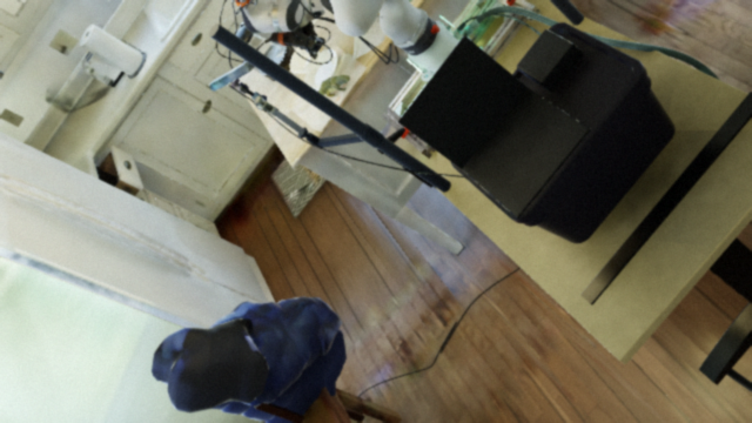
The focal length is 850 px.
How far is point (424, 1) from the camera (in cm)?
277.1
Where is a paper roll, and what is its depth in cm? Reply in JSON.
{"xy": [122, 53], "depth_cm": 423.0}
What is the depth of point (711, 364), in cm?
223.9
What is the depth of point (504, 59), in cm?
242.1
